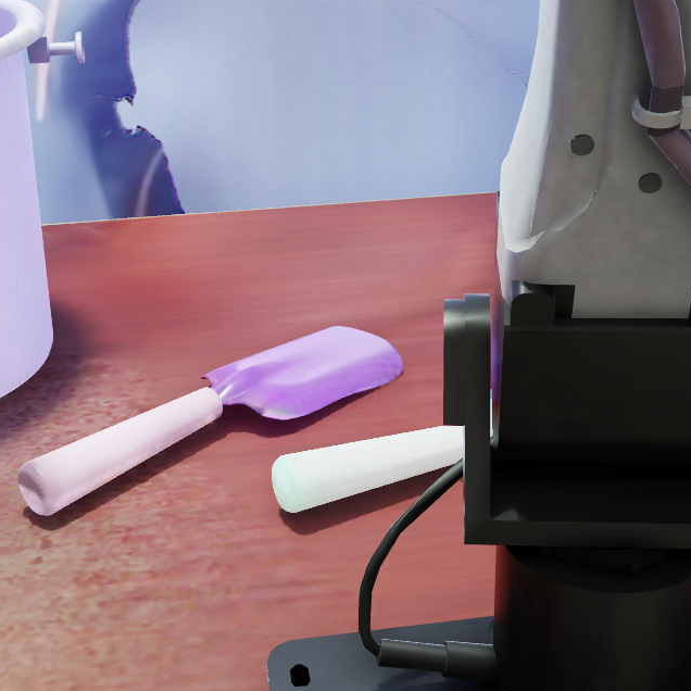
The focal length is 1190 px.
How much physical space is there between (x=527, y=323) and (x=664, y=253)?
38mm

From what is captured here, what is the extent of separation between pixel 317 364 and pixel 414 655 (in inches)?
9.85

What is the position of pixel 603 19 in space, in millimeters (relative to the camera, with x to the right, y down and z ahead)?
(54, -69, 251)

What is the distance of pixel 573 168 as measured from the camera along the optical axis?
275mm

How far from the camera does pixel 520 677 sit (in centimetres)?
34.9

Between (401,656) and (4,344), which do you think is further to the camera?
(4,344)

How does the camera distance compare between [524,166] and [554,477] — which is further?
[554,477]

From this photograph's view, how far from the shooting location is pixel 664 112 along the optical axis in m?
0.252

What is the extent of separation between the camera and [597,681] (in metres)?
0.333

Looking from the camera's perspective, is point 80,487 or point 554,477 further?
point 80,487

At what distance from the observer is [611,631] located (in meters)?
0.325

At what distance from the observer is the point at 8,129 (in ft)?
1.829

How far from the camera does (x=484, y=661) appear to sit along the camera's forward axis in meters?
0.364

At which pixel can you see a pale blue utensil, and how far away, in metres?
(352, 477), 0.498 metres

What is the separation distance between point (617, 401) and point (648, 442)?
1.9 cm

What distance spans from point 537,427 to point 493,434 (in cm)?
3.4

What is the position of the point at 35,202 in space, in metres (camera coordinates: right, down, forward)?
(-0.157, -0.072, 0.603)

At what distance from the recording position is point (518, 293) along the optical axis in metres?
0.294

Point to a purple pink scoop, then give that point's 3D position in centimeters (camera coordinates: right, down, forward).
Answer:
[335, 366], at (-0.5, 1.1, 59.7)
